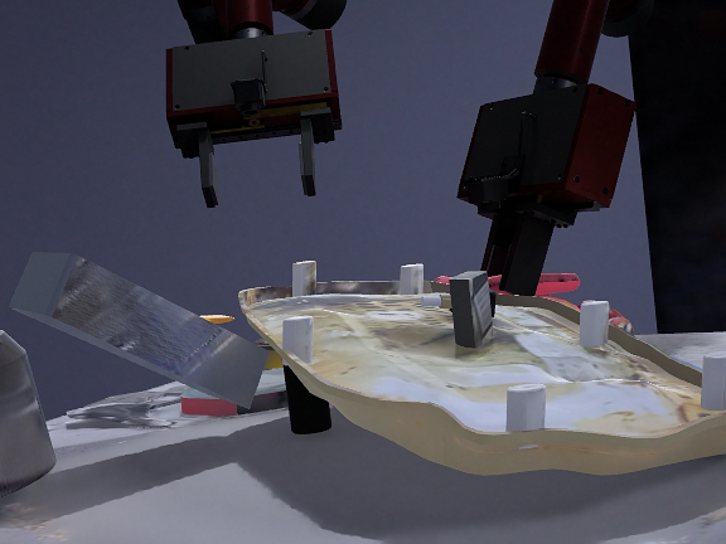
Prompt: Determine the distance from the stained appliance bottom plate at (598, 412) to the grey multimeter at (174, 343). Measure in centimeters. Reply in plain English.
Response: Around 23.8 centimeters.

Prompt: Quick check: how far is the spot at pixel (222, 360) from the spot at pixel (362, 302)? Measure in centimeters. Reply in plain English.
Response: approx 11.7 centimeters

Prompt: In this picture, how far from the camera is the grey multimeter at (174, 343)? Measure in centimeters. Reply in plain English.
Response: About 66.4 centimeters.

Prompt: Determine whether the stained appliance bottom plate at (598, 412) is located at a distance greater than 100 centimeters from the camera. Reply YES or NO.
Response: NO

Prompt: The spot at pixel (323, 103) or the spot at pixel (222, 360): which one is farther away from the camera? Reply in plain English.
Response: My answer is the spot at pixel (323, 103).

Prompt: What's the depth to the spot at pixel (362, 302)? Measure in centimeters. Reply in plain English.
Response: The depth is 76.6 centimeters.

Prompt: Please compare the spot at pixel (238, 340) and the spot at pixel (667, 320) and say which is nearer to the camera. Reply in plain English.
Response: The spot at pixel (238, 340).

